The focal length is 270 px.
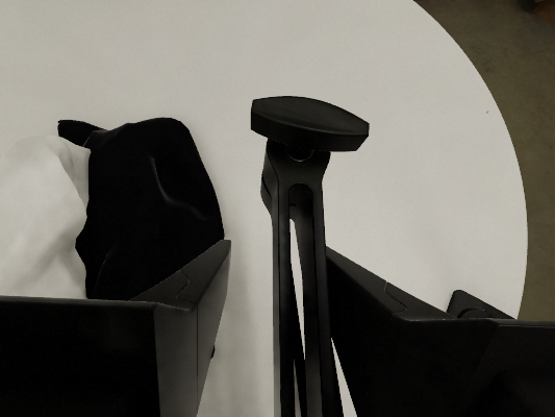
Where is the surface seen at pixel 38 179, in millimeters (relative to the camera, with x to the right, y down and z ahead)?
(-189, -22, 202)

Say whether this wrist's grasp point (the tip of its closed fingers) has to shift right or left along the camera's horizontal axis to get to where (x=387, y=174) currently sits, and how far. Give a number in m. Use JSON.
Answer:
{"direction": "right", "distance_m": 0.153}

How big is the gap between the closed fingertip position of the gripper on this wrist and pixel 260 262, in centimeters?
22.3

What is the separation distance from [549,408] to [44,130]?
48.8 cm

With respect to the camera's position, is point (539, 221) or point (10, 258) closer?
point (10, 258)

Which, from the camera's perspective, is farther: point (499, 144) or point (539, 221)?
point (539, 221)

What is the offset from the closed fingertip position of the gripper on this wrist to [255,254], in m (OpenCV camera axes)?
(-0.025, 0.038, 0.220)

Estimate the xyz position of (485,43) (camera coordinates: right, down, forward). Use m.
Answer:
(1.056, -0.841, 1.462)

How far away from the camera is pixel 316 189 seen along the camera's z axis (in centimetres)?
10.3

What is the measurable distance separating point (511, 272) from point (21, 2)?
80.6 cm

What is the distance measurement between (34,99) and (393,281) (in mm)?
538

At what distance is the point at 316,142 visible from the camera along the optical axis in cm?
8.9

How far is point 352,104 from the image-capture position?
41.0 cm

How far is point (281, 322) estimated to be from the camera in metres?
0.09

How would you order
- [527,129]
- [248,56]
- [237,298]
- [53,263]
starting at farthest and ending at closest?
[527,129], [248,56], [237,298], [53,263]

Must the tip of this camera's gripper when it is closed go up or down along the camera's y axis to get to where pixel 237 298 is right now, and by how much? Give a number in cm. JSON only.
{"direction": "down", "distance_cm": 8.7}

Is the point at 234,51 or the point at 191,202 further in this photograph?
the point at 234,51

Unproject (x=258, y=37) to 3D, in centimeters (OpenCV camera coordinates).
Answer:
(-3.1, -27.0, 42.8)

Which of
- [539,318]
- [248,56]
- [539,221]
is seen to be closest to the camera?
[248,56]

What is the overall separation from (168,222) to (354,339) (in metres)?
0.25

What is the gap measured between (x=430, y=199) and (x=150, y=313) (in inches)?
16.12

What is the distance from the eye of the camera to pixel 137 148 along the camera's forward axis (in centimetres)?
29.1

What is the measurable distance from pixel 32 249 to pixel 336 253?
216mm

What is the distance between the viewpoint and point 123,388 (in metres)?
0.04

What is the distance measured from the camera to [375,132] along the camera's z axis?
400mm

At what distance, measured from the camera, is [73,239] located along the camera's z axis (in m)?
0.22

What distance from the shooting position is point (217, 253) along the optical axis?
0.09 metres
